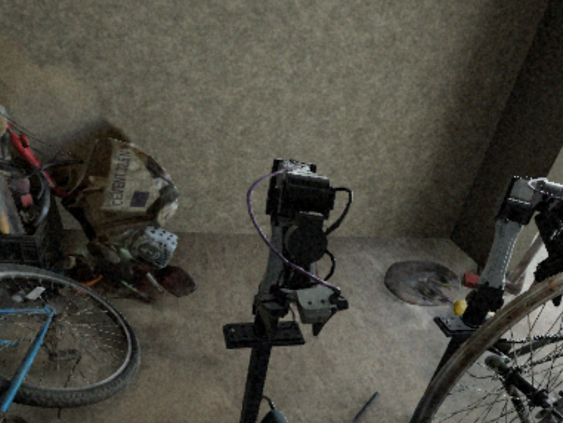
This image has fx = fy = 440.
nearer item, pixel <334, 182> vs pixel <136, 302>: pixel <136, 302>
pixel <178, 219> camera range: 2.45 m
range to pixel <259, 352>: 1.12 m
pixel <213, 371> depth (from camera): 1.55 m
